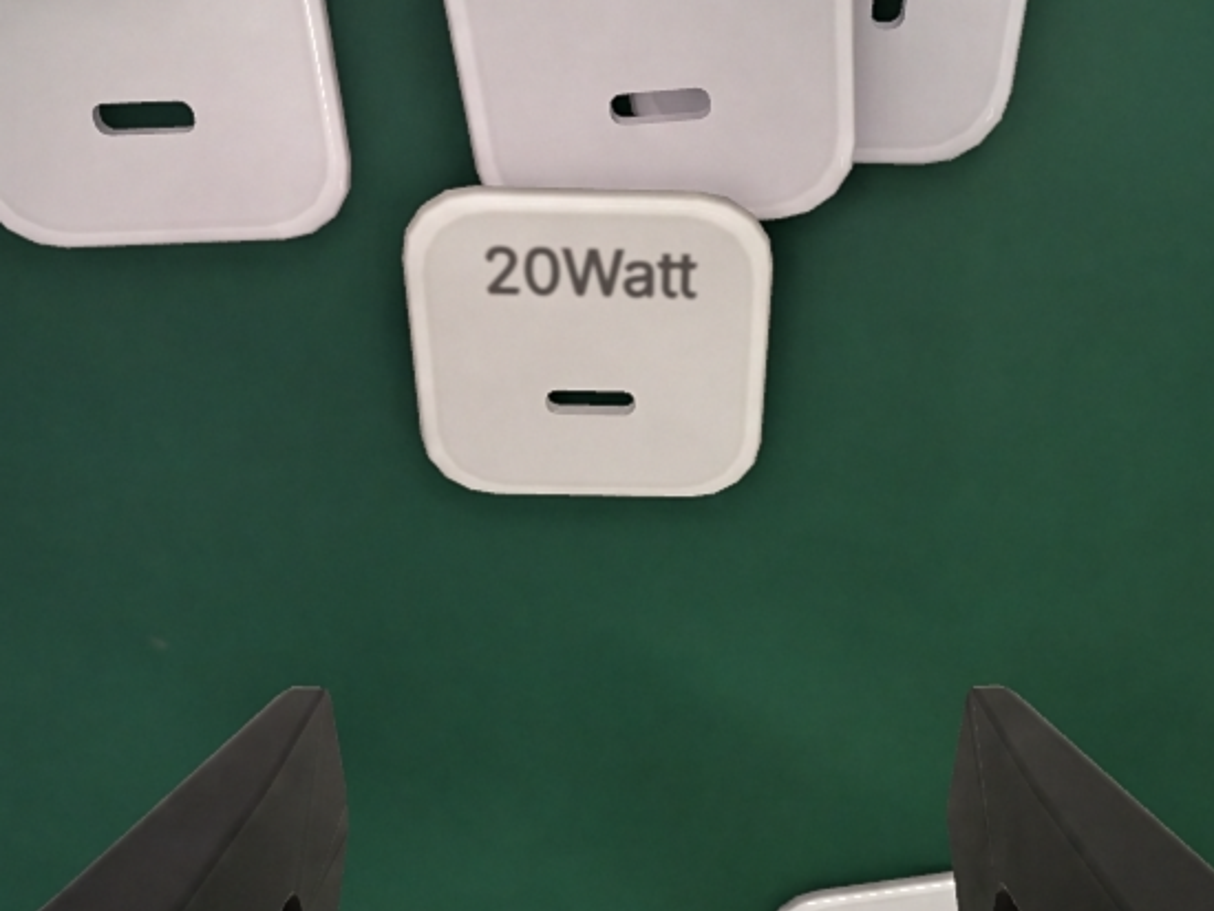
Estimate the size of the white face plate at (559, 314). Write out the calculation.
Actual size ≈ 3.2 cm
Edge pixels: (410, 338), (767, 344)
Apparent size = √((767 − 410)² + (344 − 338)²) = 357 px
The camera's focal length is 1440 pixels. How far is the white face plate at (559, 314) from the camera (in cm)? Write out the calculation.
Depth = focal length × actual size / apparent size = 1440 × 3.2 / 357 = 12.9 cm
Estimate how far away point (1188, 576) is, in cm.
14.9
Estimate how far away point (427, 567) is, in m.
0.145
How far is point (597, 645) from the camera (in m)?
0.151
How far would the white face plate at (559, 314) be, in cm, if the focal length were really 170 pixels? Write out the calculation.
Depth = focal length × actual size / apparent size = 170 × 3.2 / 357 = 1.5 cm
